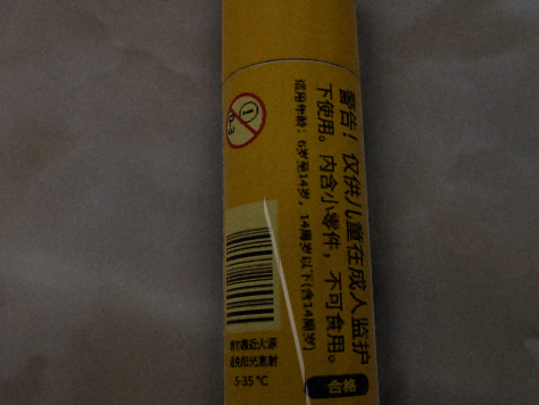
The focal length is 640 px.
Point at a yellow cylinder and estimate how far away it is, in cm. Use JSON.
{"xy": [293, 13], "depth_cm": 10.7}
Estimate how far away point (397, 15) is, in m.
0.135
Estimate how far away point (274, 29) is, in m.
0.106
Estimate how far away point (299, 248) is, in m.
0.097
